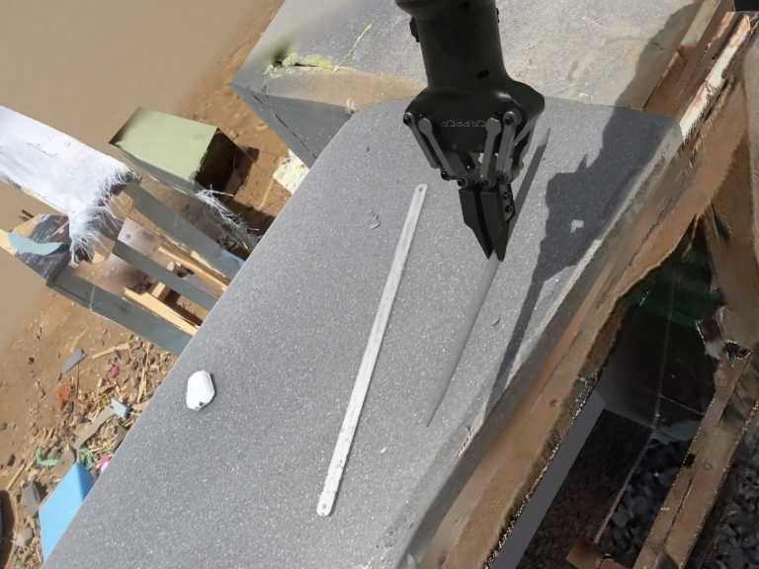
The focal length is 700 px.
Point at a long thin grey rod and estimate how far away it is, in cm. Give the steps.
Position in the image: (473, 310)
Edges: (426, 426), (496, 255)
Span in pixels = sqrt((496 - 426)^2 + (426 - 255)^2) = 185 px
True span ≈ 13.2 cm
Depth = focal length * true span / span in pixels = 700 * 13.2 / 185 = 49.9 cm
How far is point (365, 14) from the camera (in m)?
0.85
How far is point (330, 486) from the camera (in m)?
0.54
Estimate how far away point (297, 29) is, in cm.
91.5
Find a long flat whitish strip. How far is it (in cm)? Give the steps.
Position in the image: (372, 351)
Edges: (322, 515), (421, 183)
Span in pixels = sqrt((421 - 322)^2 + (515 - 183)^2) = 346 px
True span ≈ 30.3 cm
Depth = focal length * true span / span in pixels = 700 * 30.3 / 346 = 61.3 cm
